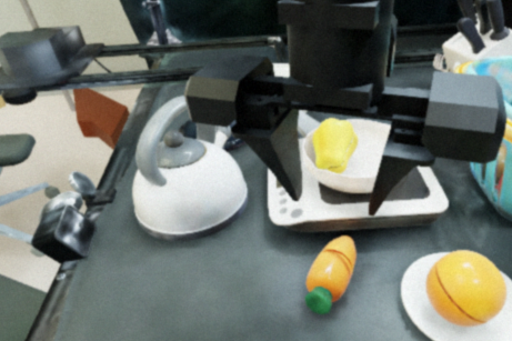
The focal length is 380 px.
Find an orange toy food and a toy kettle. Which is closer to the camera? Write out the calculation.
Orange toy food: pixel (321, 274), depth ≈ 31.0 cm
Toy kettle: pixel (197, 196), depth ≈ 37.5 cm
Depths: 31.0 < 37.5
Closer to the camera: orange toy food
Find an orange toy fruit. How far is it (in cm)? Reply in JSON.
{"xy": [464, 278], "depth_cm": 27.4}
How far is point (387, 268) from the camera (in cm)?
35.7
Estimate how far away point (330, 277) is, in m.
0.308
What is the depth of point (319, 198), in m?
0.389
